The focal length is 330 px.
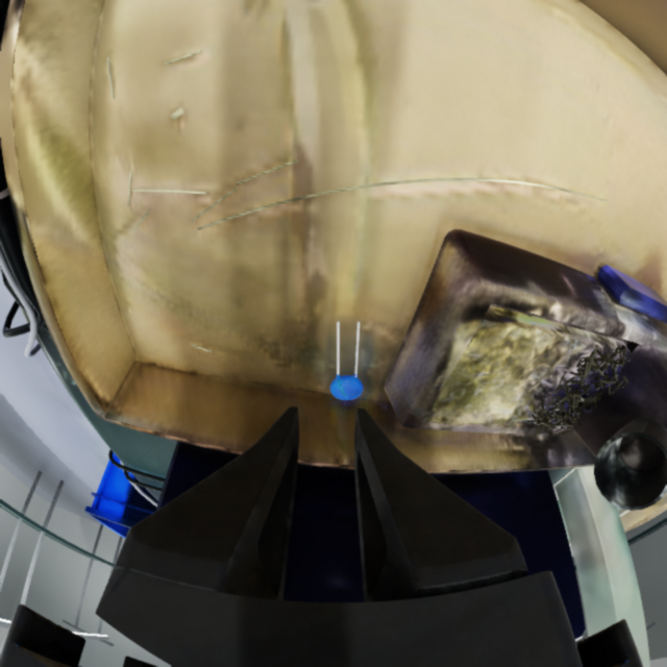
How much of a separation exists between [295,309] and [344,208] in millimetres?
39

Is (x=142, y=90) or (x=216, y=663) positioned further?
(x=142, y=90)

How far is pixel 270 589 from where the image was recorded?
6.2 cm

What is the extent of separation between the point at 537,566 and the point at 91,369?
207 mm

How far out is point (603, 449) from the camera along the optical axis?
3.40 inches

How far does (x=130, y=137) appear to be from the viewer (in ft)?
0.232

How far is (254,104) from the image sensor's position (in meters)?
0.068

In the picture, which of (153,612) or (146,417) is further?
(146,417)

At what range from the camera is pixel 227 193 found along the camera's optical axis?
8.3 cm

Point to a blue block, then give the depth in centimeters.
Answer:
[622, 283], 8.1 centimeters

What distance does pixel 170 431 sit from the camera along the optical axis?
11.7cm

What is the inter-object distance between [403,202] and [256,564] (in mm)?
96

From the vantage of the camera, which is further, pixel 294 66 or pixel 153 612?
pixel 294 66

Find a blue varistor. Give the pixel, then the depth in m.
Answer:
[343, 385], 0.130 m

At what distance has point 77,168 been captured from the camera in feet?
0.228

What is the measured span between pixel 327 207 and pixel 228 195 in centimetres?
2.8

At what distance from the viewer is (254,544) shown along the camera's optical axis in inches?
2.07

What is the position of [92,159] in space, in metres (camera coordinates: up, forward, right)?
(0.055, 0.073, -0.076)

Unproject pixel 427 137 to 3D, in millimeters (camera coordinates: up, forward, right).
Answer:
(52, 73, 25)
